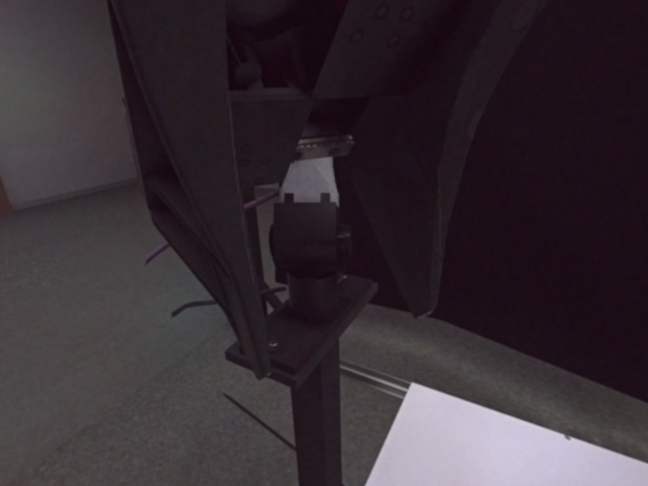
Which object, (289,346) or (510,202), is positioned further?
(510,202)

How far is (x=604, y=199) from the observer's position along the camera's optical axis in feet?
2.800

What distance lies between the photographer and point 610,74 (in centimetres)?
77.4

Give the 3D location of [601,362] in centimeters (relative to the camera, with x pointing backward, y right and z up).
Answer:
(-98.5, 73.7, -32.0)

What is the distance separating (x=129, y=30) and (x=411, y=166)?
4.16 inches

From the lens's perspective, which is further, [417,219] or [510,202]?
[510,202]

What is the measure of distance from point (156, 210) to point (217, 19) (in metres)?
0.084

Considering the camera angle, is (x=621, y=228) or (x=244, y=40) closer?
(x=244, y=40)

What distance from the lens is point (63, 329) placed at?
5.245 feet

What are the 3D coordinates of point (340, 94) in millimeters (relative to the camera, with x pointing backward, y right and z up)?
(-129, 5, 53)

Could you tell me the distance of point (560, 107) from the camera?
32.97 inches

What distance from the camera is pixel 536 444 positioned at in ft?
0.933

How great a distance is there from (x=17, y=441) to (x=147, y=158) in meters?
1.450

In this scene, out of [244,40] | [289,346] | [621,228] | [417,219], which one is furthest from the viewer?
[621,228]

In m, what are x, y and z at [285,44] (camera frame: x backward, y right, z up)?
(-0.118, -0.013, 0.066)

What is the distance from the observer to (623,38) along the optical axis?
0.745 meters

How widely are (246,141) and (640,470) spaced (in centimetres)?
35.1

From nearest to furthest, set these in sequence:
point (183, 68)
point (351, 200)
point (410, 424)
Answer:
point (183, 68), point (410, 424), point (351, 200)

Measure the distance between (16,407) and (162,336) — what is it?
0.528 metres

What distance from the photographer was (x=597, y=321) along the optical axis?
3.129 feet

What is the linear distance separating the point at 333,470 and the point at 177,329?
124.0cm

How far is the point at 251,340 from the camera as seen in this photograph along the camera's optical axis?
0.357ft

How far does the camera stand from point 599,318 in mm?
948
